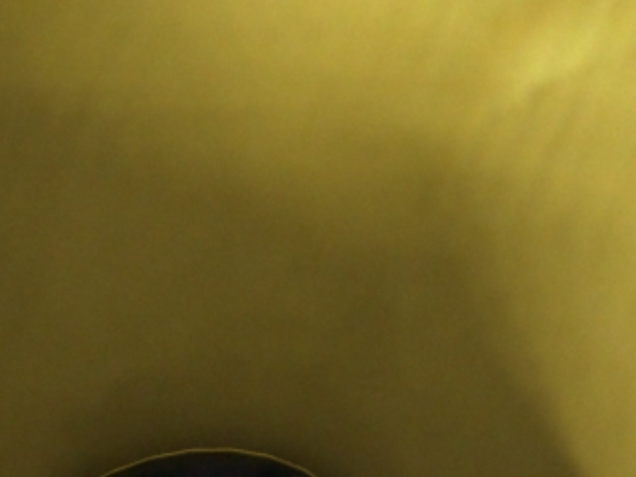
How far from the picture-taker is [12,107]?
11.0cm

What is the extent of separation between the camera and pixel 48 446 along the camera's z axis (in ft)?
0.357

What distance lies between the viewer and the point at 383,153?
0.367 feet

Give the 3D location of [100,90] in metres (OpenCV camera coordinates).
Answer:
(-0.022, -0.015, 0.111)

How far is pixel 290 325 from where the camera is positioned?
111 millimetres

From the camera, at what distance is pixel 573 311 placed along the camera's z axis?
0.112 meters

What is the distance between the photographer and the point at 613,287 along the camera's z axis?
0.369ft

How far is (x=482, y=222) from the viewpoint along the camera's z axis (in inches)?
4.41

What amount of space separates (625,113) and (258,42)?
1.53 inches

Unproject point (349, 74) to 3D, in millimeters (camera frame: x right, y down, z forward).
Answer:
(3, -17, 112)

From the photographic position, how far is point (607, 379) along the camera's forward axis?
112 millimetres

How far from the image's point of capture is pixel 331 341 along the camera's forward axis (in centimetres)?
11.1

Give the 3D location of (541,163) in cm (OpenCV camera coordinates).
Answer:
(2.3, -0.8, 11.3)
